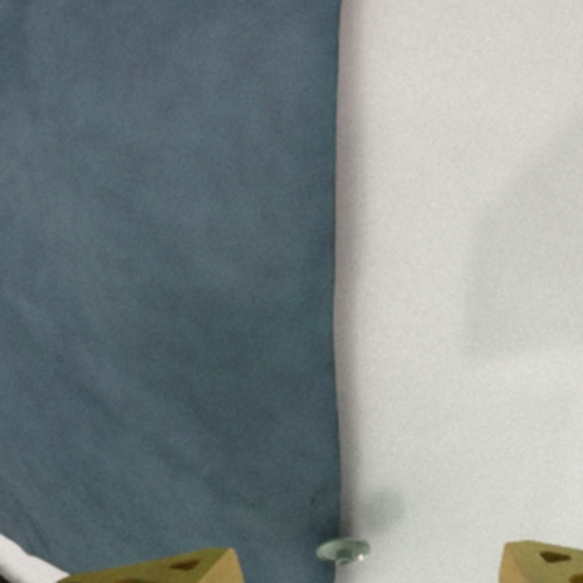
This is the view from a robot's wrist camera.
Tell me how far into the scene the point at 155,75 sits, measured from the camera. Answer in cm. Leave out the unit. 12.4
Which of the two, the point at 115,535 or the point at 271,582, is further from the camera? point at 115,535
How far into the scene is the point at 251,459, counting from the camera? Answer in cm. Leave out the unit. 14.0
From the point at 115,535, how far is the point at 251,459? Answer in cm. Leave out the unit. 9.7
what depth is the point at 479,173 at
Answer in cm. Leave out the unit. 11.0
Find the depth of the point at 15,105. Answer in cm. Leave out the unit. 14.8
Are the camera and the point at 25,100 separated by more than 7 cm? yes
